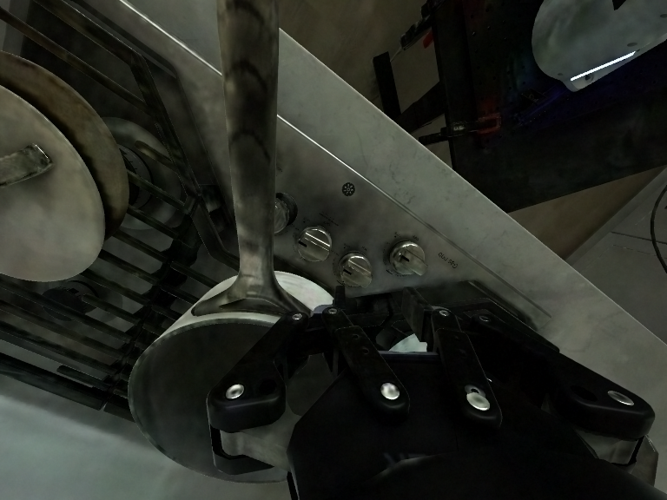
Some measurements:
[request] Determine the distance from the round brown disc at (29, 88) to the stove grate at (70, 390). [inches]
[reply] 15.4
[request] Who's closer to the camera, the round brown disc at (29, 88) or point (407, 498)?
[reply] point (407, 498)
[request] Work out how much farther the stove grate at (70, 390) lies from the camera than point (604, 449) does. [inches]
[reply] 10.2
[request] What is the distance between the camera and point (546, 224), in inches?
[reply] 50.0
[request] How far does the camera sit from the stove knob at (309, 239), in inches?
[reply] 9.9
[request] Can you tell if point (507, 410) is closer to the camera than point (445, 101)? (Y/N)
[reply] Y.
